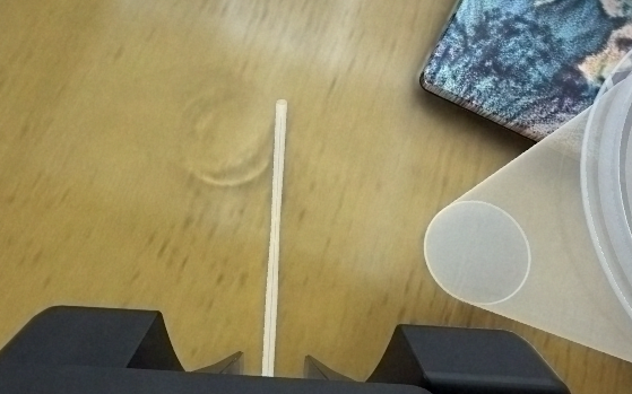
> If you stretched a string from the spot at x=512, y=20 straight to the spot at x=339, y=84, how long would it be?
Around 0.108 metres.
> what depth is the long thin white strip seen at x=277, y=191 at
I'd say 0.183 metres.
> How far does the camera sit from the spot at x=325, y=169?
Maybe 0.197 metres.
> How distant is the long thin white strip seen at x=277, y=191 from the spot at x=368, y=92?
It's about 0.088 metres.
